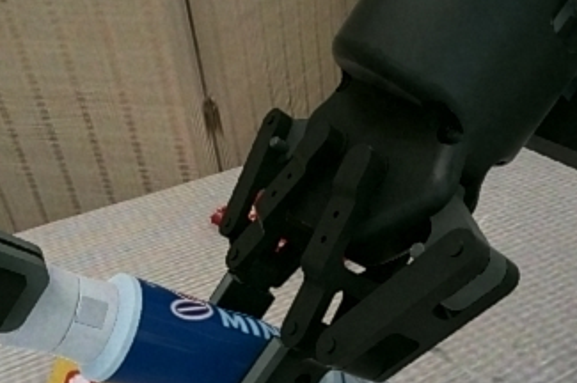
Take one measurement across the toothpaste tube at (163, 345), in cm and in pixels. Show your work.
True size: about 7.1 cm
Opposite edges: (35, 303), (244, 373)
Apparent size = sqrt((244 - 35)^2 + (373 - 303)^2) = 220 px
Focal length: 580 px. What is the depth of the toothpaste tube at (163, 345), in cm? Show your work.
Depth = focal length * true size / apparent size = 580 * 7.1 / 220 = 18.7 cm
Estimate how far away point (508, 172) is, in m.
0.679
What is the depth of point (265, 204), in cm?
21.5
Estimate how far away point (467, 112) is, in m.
0.167
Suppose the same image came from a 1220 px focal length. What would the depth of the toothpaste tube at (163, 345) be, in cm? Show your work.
Depth = focal length * true size / apparent size = 1220 * 7.1 / 220 = 39.4 cm
